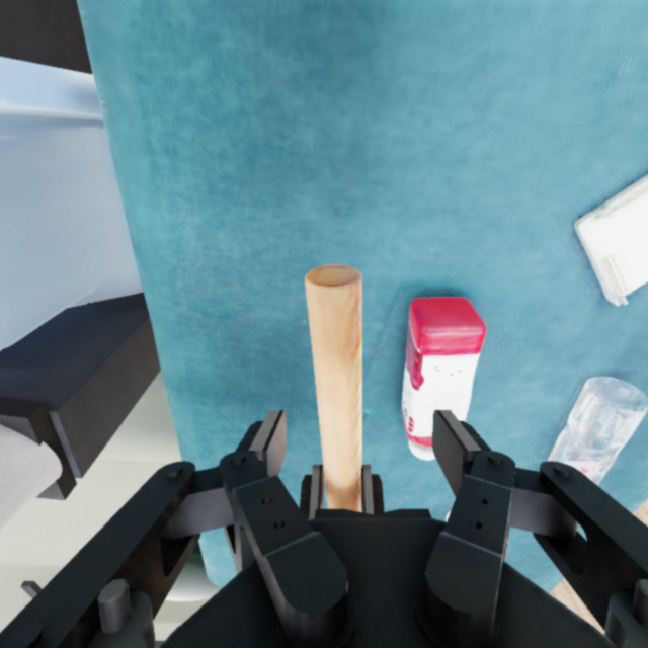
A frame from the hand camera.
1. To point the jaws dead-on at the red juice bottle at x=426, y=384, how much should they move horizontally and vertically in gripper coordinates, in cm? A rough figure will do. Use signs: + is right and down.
(7, 3)
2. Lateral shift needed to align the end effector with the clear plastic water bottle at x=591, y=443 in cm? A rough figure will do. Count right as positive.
27
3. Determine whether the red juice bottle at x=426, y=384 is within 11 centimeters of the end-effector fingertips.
no
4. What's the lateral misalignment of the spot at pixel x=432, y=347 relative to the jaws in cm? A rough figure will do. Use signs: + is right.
7
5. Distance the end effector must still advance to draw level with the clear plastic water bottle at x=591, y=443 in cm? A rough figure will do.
19
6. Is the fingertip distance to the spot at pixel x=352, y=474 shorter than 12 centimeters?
yes
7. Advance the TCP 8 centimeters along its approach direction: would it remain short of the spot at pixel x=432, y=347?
yes
